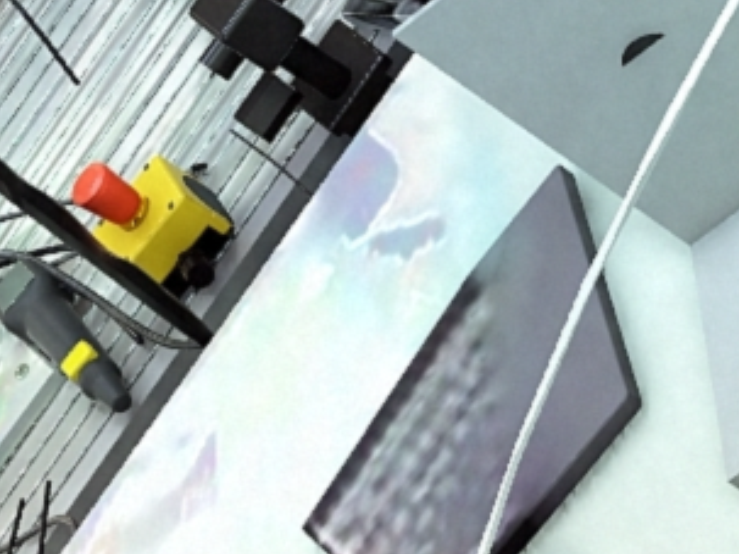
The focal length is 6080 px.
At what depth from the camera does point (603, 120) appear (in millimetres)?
3668

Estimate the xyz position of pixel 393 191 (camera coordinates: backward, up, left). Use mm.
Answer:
(-3974, 56, -16)

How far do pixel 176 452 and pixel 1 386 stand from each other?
1.032 ft

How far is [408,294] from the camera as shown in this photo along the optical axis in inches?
153.74

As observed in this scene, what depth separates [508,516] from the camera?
3.684 meters

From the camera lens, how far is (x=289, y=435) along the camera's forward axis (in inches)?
154.63

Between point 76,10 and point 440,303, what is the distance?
2.341ft

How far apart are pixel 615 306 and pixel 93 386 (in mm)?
569

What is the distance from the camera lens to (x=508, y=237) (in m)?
3.825

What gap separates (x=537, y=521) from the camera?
3675 mm

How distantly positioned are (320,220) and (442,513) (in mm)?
348

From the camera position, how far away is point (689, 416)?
142.80 inches

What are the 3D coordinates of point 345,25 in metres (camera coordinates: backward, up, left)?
(-4.192, 0.173, 0.017)

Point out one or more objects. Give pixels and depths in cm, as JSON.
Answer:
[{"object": "enabling switch", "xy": [96, 377], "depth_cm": 418.6}]

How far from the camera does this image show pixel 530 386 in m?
3.732
